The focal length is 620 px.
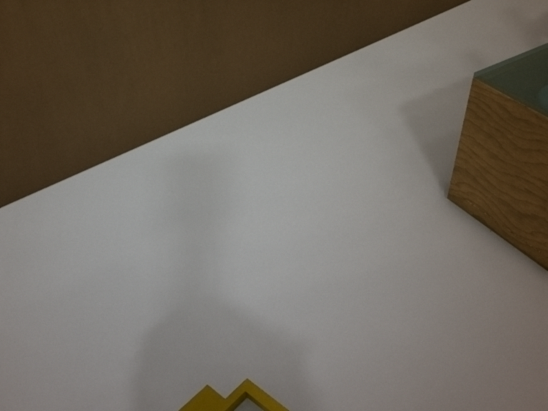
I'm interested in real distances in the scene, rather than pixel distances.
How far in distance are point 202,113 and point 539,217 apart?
287 mm

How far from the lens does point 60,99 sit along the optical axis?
443mm

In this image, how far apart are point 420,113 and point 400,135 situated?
0.041 m

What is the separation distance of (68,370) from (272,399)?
0.192m

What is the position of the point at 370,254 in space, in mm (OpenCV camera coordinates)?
(64, 32, 410)

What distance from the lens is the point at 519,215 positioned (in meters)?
0.397

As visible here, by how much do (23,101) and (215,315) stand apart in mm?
200

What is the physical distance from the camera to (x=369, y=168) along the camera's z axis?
481 millimetres

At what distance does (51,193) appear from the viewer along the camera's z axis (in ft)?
1.523

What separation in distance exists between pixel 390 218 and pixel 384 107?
0.482 ft

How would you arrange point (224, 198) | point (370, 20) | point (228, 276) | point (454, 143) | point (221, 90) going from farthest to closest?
point (370, 20), point (221, 90), point (454, 143), point (224, 198), point (228, 276)

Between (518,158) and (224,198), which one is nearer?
(518,158)

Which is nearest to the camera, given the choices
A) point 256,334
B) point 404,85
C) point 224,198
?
point 256,334

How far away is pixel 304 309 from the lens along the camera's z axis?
0.376 meters

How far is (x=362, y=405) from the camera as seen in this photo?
1.070ft

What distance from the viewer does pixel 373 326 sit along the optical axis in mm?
365

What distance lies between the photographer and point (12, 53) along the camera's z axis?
40.4 cm

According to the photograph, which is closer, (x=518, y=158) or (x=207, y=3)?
(x=518, y=158)

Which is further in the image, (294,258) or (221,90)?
(221,90)

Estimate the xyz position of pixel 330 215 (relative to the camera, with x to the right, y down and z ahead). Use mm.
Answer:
(40, 7, 440)

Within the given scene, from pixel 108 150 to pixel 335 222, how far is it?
19.1cm

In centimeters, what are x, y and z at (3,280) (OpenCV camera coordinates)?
(-17.3, 4.8, 39.8)

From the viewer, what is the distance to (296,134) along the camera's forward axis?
0.517 meters
